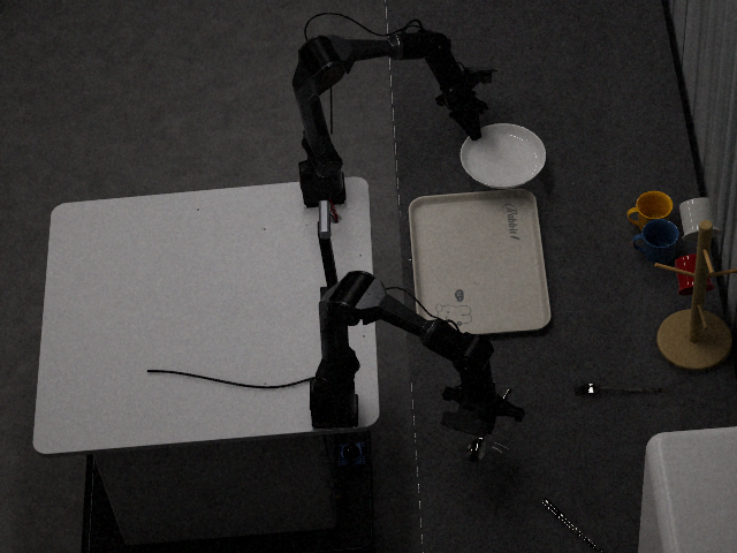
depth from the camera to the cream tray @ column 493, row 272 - 4.35m
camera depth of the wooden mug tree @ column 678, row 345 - 4.19m
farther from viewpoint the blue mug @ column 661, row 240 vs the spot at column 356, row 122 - the spot at column 356, row 122
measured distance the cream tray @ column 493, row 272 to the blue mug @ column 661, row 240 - 0.36m
